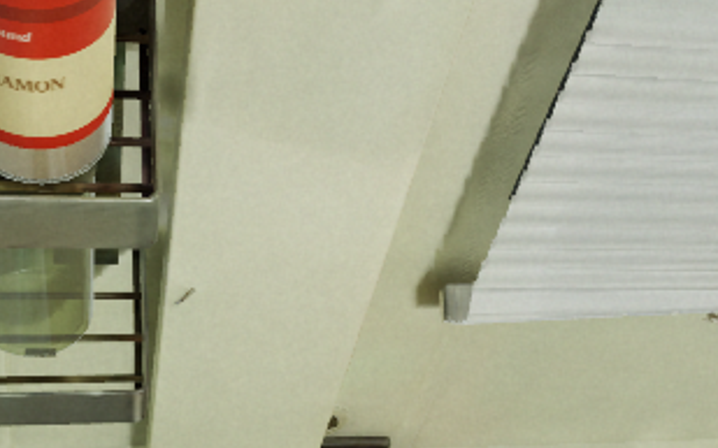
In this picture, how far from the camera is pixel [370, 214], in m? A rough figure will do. 0.54 m
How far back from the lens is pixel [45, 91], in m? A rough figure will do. 0.38 m
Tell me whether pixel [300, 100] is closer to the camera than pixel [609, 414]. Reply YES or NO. YES
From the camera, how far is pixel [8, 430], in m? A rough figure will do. 0.71 m
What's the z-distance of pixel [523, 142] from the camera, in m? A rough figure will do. 0.74 m
